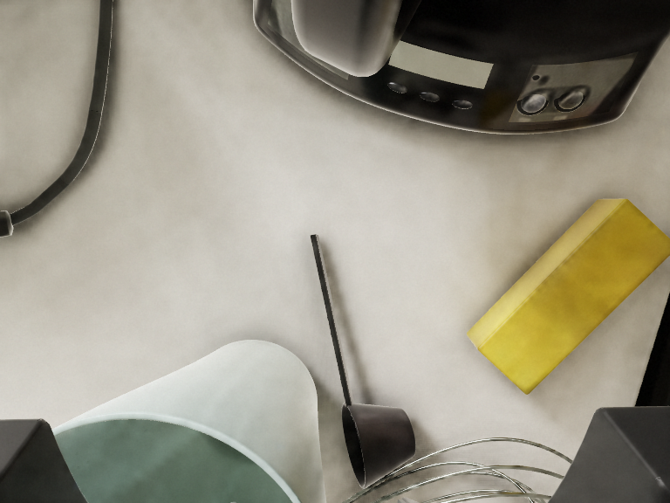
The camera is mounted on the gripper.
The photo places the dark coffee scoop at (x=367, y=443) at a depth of 0.22 meters.
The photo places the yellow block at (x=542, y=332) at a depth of 0.22 meters.
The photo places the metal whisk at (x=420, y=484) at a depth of 0.21 meters.
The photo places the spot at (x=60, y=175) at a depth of 0.24 meters.
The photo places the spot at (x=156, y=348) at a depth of 0.25 meters.
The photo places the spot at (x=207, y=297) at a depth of 0.25 meters.
